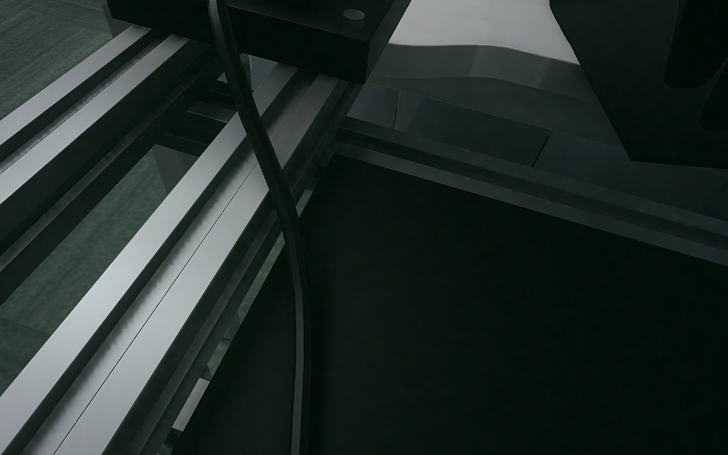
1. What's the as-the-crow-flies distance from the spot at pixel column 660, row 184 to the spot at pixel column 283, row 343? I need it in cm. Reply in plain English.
About 122.5 centimeters, straight-line.
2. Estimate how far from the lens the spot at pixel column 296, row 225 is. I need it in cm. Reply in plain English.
14.9 centimeters, roughly.
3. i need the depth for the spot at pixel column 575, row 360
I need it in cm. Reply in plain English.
15.1 centimeters or so.
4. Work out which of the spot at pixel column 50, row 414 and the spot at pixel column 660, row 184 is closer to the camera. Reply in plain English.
the spot at pixel column 50, row 414
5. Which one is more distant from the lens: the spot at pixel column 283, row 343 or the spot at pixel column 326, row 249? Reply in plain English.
I think the spot at pixel column 326, row 249.
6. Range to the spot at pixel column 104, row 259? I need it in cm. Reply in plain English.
That's 103.1 centimeters.
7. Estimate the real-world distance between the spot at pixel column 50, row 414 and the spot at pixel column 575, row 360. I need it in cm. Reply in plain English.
15.1 centimeters or so.
